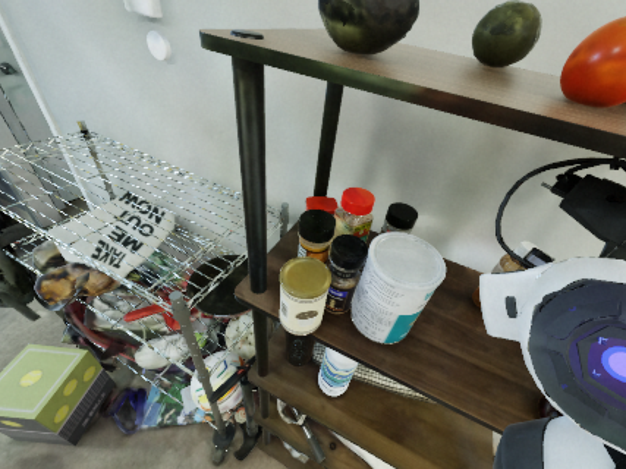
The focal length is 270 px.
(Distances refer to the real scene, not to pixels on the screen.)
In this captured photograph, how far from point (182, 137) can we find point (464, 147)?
827mm

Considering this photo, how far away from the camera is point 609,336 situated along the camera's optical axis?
0.364 feet

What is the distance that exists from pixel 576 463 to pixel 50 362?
1.48 meters

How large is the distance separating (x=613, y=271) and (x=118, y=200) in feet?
4.72

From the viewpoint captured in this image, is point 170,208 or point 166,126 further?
point 170,208

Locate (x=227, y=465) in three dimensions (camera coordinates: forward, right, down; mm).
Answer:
(1106, -334, 923)

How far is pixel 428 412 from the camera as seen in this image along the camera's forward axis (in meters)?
0.66

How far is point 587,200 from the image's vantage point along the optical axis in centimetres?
23.5

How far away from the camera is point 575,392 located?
116 millimetres

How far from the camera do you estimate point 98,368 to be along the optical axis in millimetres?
1176

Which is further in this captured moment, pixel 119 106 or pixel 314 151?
pixel 119 106

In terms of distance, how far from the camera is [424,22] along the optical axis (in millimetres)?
465

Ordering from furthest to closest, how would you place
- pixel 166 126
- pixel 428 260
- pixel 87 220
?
pixel 87 220, pixel 166 126, pixel 428 260

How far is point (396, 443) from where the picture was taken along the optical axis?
1.989 feet

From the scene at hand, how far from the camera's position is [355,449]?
0.84m

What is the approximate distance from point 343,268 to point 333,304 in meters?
0.08

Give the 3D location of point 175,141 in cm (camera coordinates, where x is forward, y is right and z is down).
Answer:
(93.1, -45.3, -31.0)
